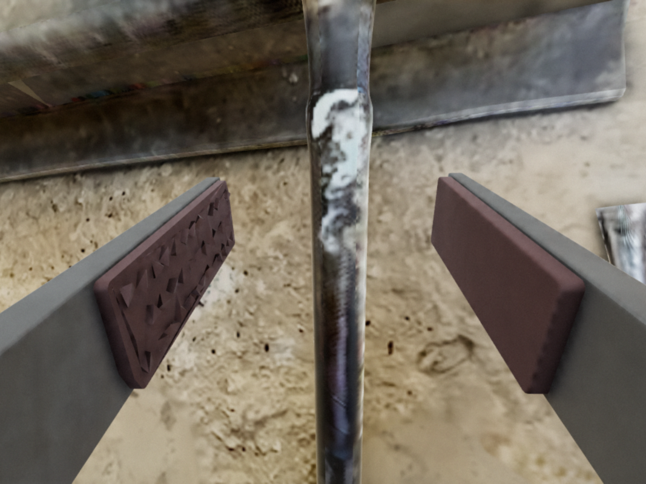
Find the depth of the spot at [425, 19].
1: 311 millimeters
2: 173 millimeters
2
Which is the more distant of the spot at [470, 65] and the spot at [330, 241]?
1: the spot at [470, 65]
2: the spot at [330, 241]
1
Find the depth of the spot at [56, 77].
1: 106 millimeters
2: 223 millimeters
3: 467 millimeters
2
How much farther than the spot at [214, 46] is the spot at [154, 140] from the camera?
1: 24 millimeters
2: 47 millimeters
2
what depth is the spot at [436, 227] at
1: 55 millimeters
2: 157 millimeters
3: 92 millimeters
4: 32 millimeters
3
